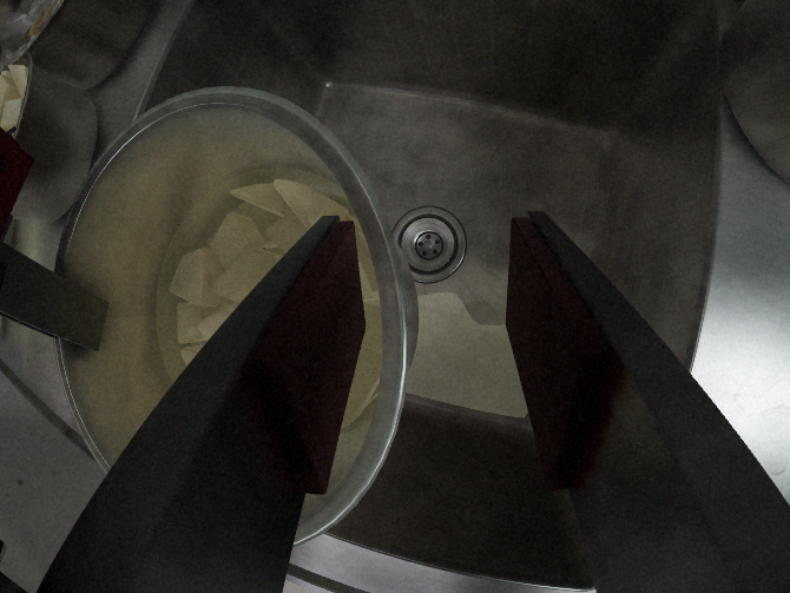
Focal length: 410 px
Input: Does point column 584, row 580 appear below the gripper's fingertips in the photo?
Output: Yes
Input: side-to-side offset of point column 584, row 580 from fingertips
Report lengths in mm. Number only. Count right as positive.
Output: 109
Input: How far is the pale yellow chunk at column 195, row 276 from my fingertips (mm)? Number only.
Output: 166
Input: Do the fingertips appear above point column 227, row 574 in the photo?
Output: Yes
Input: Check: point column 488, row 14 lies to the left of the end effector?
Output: No
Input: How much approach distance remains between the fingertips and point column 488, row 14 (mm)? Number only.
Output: 412
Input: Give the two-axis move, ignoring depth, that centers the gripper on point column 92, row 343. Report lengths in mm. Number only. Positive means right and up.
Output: [-161, -55]
